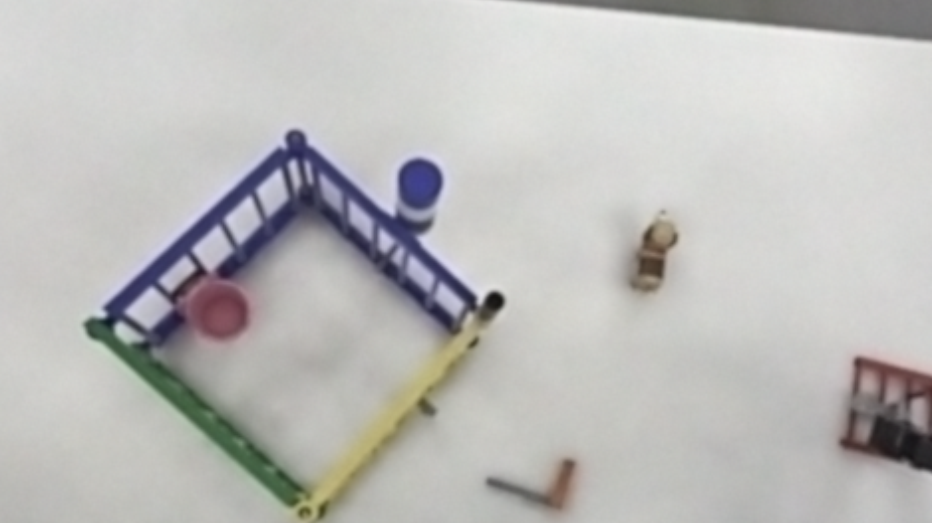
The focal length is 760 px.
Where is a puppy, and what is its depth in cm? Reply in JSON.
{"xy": [652, 255], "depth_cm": 62.0}
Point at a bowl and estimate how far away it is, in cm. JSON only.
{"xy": [205, 309], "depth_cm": 53.7}
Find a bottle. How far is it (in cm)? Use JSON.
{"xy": [420, 181], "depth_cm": 46.3}
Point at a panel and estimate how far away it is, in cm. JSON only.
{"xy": [237, 452], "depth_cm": 45.0}
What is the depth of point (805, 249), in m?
0.692
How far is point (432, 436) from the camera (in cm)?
58.8
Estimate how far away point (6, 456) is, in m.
0.522
